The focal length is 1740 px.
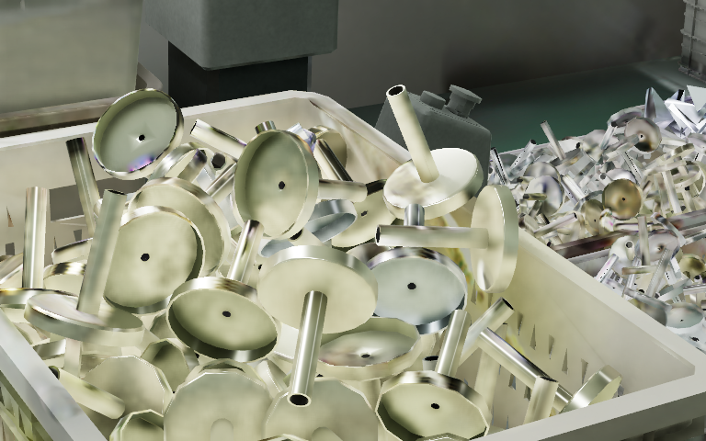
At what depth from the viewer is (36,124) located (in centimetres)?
155.0

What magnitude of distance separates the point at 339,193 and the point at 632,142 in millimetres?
1742

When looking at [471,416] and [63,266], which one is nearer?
[471,416]

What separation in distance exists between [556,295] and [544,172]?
66.83 inches

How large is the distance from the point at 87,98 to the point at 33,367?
28.17 inches

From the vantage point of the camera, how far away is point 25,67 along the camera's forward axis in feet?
5.066

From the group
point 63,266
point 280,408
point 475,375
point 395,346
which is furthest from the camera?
point 475,375

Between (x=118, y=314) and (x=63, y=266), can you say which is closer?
(x=118, y=314)

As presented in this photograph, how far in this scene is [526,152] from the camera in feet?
9.099

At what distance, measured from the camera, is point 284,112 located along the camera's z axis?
4.157 feet

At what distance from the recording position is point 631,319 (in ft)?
3.198

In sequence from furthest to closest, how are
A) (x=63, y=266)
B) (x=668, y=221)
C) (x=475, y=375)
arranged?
(x=668, y=221), (x=475, y=375), (x=63, y=266)

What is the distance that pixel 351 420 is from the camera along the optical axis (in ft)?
3.064

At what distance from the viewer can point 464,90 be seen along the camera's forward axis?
202.8 centimetres

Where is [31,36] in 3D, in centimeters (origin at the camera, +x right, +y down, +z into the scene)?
(-28.3, -16.2, 153.2)

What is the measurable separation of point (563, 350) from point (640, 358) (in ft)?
0.242

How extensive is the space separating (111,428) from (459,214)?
0.891 feet

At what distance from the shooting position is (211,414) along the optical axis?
934 millimetres

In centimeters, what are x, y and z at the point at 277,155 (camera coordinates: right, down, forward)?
(-4.5, -3.8, 103.0)

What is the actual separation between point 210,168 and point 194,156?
0.097 metres

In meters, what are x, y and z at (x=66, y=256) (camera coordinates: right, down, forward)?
(-0.180, 0.023, 1.094)

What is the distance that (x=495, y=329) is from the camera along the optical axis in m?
1.027

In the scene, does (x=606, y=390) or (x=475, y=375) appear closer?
(x=606, y=390)
